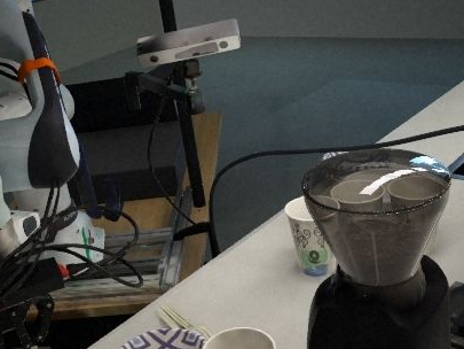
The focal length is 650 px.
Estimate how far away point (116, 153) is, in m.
1.90
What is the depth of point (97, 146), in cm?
198.1
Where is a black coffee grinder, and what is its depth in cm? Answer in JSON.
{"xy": [411, 327], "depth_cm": 60.3}
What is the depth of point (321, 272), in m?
1.07
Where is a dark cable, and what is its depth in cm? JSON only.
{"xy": [376, 146], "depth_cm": 108.8}
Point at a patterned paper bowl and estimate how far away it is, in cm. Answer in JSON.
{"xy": [155, 339], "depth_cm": 95.2}
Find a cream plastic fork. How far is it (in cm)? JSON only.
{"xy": [167, 310], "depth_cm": 105.7}
